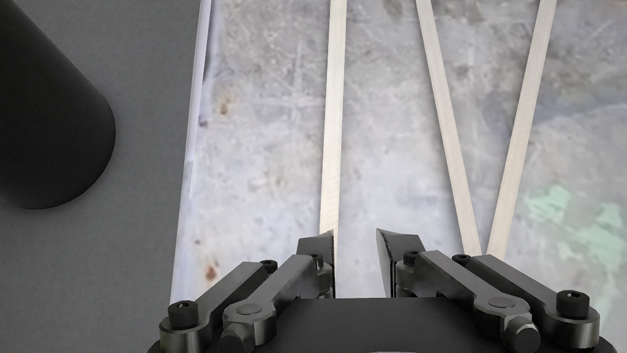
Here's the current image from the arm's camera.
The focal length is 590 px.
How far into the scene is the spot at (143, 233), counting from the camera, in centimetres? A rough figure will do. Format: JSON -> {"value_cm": 50}
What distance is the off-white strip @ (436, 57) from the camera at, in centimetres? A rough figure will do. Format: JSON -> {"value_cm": 28}
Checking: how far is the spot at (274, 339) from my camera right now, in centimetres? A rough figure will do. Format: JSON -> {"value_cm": 12}
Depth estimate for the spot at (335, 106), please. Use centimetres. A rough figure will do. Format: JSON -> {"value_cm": 27}
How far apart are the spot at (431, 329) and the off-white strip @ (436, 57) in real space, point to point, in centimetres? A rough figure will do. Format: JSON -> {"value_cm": 18}
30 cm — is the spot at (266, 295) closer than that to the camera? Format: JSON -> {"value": true}
